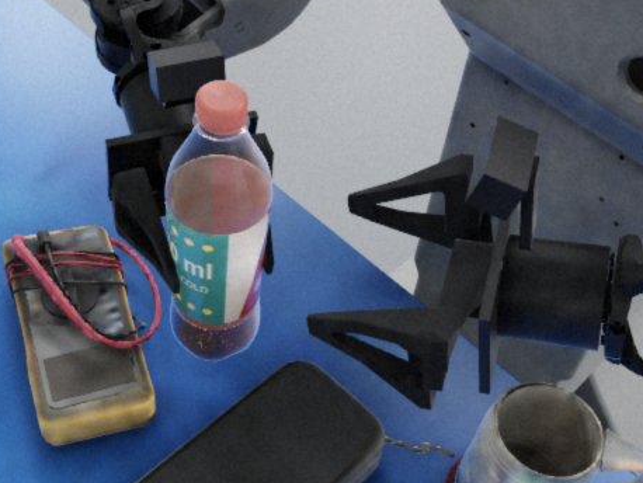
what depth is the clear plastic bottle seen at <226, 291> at 24.8 in
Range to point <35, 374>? 28.6 in
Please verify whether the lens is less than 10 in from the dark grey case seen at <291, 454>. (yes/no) no
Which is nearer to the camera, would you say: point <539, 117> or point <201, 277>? point <201, 277>
